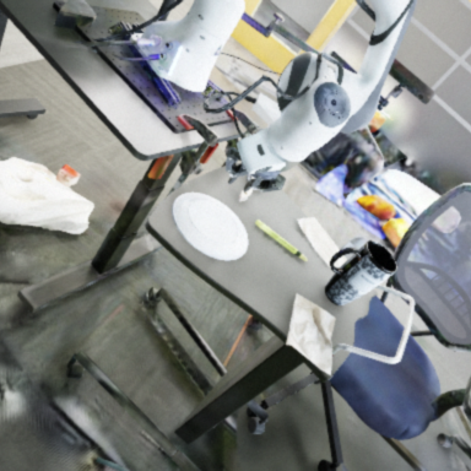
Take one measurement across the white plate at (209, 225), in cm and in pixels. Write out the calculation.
True size ≈ 18.7 cm
Opposite edges: (180, 196), (240, 256)
Size in the image = sqrt((240 - 180)^2 + (256 - 196)^2) = 85 px
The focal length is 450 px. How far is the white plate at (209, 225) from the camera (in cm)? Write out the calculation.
Distance = focal length * true size / size in the image = 450 * 18.7 / 85 = 99.0 cm
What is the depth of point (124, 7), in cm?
131.6
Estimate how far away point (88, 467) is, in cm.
118.9
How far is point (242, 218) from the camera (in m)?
1.064
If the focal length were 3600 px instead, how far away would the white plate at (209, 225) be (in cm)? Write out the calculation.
Distance = focal length * true size / size in the image = 3600 * 18.7 / 85 = 792.0 cm
